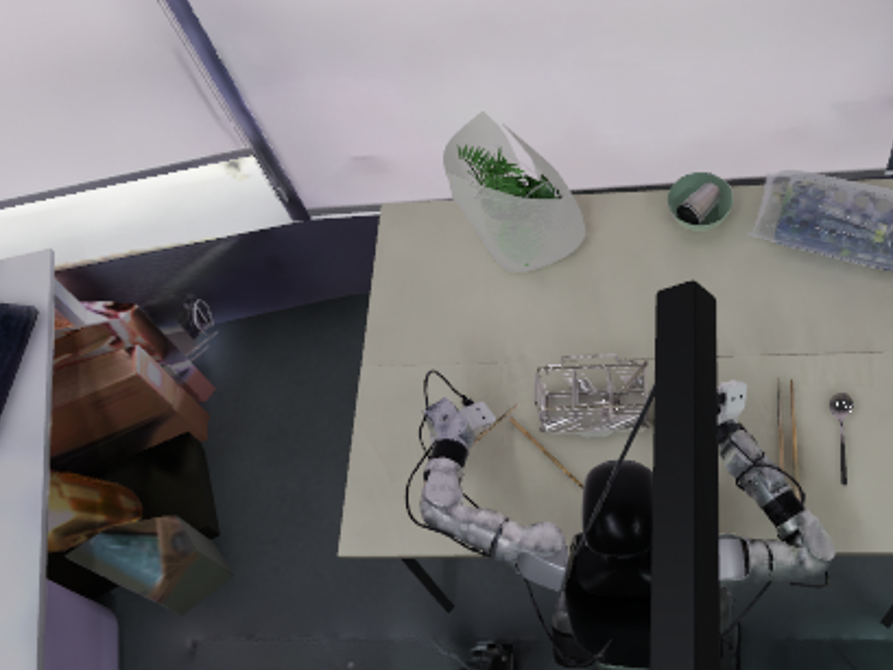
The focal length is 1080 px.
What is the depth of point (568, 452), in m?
2.08
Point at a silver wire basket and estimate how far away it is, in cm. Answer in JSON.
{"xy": [581, 422], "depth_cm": 208.0}
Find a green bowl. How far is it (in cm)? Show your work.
Pixel: (677, 188)
Edge pixels: (668, 201), (733, 201)
Apparent size = 733 - 668 = 65 px
True size ~ 13.4 cm
Distance = focal length * true size / apparent size = 1080 * 13.4 / 65 = 222.6 cm
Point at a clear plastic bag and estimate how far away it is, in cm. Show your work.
Pixel: (832, 206)
Edge pixels: (847, 261), (866, 184)
Apparent size = sqrt((866 - 847)**2 + (261 - 184)**2) = 79 px
True size ~ 15.8 cm
Distance = focal length * true size / apparent size = 1080 * 15.8 / 79 = 216.0 cm
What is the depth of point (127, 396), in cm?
272.7
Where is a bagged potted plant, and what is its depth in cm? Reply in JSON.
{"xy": [529, 236], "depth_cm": 207.8}
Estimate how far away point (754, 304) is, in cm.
217.4
